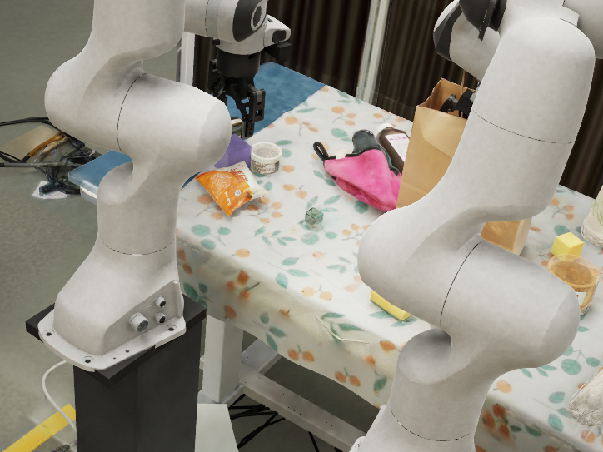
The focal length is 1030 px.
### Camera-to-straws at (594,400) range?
approximately 1.43 meters

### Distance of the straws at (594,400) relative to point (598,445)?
approximately 0.06 meters

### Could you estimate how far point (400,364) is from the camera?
approximately 1.20 meters

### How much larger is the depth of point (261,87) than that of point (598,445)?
approximately 0.71 meters

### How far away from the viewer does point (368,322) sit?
approximately 1.59 meters

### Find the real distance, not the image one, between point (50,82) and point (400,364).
approximately 0.58 meters

